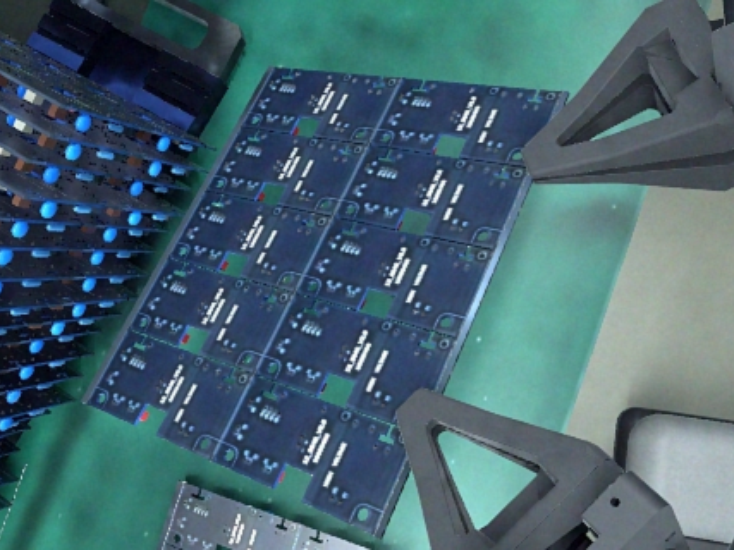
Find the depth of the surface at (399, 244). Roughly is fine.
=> Around 35 centimeters.
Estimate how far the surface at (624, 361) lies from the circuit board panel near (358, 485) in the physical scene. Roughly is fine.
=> Around 97 centimeters.
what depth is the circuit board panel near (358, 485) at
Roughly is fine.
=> Around 31 centimeters.
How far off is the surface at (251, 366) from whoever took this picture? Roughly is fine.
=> Around 35 centimeters.
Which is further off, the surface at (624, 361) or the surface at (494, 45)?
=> The surface at (624, 361).
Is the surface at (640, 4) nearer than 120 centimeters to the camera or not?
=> Yes.
